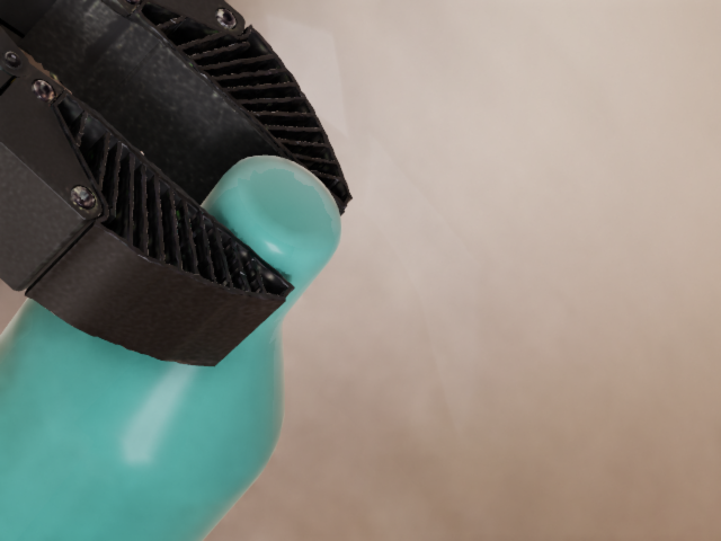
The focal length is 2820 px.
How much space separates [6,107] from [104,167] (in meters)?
0.023

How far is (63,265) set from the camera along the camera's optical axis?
1.804ft

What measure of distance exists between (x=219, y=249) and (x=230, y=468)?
0.060m

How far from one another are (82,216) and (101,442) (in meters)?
0.065

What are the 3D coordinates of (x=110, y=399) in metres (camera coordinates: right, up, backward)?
(-0.052, -0.027, -0.586)

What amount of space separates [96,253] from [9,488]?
3.12 inches

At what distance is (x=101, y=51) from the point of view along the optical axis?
0.591 meters

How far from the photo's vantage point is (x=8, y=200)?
0.545 meters

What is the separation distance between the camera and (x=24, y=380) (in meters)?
0.595

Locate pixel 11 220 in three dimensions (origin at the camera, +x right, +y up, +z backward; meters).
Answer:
(-0.068, 0.010, -0.548)

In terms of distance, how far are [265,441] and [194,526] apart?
2.4 cm

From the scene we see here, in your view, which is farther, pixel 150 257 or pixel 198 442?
pixel 198 442

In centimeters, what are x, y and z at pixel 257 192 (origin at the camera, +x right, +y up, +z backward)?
(-2.1, 1.6, -57.0)

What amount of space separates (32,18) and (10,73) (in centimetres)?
4.6

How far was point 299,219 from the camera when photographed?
572 mm

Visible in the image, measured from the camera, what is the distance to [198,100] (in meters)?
0.589

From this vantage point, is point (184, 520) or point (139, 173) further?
point (184, 520)

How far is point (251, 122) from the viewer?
588mm

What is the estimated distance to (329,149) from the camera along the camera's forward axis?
1.965 ft

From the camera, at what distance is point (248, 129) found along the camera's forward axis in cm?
58.8
